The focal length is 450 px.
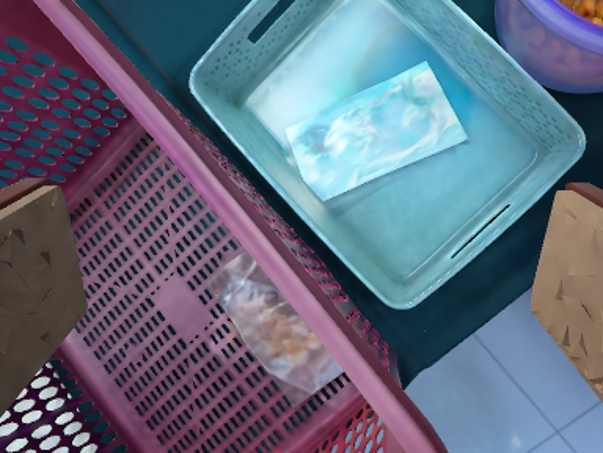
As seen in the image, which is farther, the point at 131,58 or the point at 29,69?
the point at 29,69

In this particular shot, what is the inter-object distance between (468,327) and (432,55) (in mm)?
288

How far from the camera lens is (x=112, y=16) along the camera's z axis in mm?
597

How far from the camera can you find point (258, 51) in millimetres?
493

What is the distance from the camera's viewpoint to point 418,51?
47.2cm

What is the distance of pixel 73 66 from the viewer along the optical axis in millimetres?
483

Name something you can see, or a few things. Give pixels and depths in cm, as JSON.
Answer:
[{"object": "light teal basket", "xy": [321, 66], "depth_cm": 50.3}, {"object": "pale cyan bag", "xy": [399, 114], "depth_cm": 47.4}, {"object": "large magenta basket", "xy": [226, 200], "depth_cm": 23.3}]

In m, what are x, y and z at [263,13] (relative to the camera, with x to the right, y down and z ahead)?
(-0.038, -0.214, 0.457)

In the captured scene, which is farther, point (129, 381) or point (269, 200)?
point (129, 381)

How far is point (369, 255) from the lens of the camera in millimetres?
475

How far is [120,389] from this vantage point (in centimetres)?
58.2

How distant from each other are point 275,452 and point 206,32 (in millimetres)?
503

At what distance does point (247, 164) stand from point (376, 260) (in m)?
0.189

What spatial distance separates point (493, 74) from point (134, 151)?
433 mm

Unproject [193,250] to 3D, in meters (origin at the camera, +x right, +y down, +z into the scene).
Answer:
(-0.130, 0.030, 0.560)

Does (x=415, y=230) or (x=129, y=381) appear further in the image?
(x=129, y=381)

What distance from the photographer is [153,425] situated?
568 millimetres

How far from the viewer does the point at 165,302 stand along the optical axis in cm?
56.6
